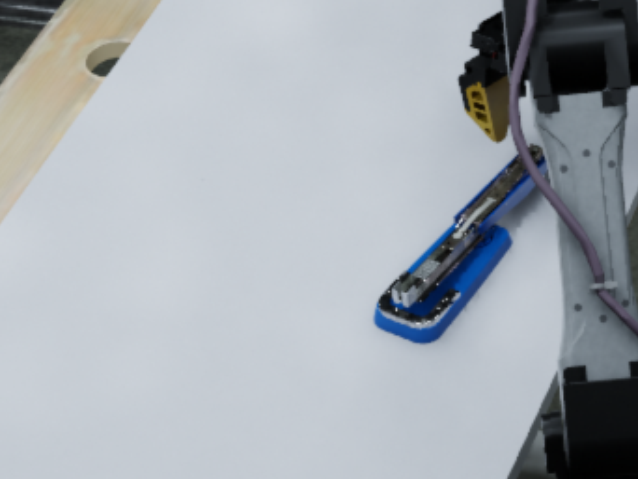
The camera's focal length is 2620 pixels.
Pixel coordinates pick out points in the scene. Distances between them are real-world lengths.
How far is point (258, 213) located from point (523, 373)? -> 29 cm
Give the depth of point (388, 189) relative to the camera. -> 216 cm
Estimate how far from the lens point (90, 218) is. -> 218 cm
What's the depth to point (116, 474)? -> 196 cm
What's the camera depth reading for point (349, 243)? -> 212 cm
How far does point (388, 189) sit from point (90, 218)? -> 25 cm
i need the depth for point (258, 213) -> 216 cm
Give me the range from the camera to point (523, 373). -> 199 cm
